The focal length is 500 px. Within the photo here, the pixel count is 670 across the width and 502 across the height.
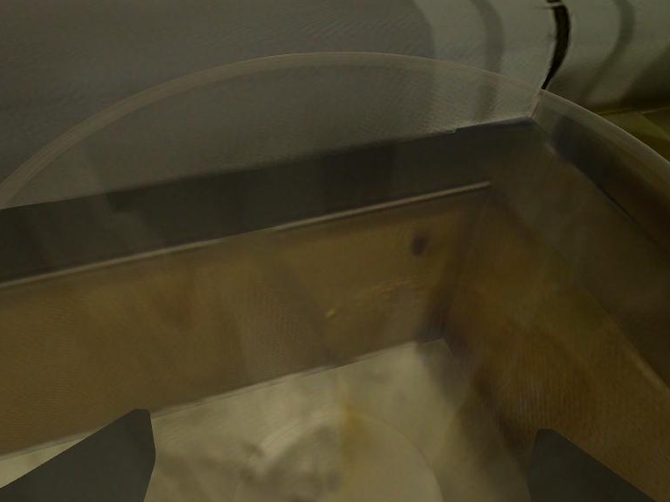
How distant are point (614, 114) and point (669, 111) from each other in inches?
1.49

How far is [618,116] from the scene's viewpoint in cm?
25.0

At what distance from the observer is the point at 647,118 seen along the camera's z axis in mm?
249

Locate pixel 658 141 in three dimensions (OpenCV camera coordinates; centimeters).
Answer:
(15.4, -5.2, 23.6)

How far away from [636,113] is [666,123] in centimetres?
1.8

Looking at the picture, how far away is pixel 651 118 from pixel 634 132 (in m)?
0.027

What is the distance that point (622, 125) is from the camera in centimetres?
24.5

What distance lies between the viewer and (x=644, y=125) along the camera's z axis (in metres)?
0.245

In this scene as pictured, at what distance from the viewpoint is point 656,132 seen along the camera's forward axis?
24.1 cm

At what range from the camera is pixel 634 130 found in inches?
9.53

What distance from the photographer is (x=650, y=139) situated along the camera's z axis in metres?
0.237

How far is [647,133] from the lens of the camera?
0.788ft

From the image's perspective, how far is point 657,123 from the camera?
0.255 meters

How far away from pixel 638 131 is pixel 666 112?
3.6 centimetres

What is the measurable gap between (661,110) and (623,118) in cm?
3.3

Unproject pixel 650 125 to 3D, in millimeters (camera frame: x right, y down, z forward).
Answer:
(156, -61, 245)

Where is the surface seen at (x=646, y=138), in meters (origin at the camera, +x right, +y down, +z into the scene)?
(0.150, -0.054, 0.238)
